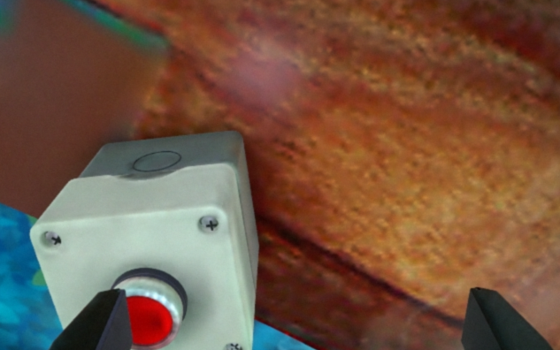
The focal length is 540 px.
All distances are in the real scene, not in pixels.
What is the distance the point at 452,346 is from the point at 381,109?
157mm

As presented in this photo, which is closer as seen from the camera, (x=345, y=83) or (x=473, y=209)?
(x=345, y=83)

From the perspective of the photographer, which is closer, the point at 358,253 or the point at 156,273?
the point at 156,273

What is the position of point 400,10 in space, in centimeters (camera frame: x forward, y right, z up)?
(23.8, 5.3, 7.3)

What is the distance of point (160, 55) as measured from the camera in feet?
0.808

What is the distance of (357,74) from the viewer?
250mm

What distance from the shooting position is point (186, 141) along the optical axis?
254 millimetres

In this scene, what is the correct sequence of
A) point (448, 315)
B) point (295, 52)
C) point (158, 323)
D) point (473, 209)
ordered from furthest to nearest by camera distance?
point (448, 315) → point (473, 209) → point (295, 52) → point (158, 323)

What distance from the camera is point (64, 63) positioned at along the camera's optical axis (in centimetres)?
24.8

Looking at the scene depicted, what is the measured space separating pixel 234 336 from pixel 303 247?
0.087 metres

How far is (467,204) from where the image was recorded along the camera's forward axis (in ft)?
0.915

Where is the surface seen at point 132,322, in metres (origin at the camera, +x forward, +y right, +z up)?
(0.195, -0.053, -0.053)

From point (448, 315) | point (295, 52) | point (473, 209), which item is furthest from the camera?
point (448, 315)

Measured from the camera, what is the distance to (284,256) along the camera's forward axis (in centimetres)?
29.3

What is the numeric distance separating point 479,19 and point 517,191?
0.091m

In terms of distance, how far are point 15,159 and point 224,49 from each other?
0.120 meters

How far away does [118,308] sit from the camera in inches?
5.70

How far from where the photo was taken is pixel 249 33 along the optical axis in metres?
0.242

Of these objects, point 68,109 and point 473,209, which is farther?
point 473,209

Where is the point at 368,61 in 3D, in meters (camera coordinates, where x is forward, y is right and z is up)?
(0.247, 0.041, 0.052)

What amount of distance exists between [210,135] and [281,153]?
0.036 metres

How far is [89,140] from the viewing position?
0.264m

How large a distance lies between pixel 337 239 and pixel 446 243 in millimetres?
58
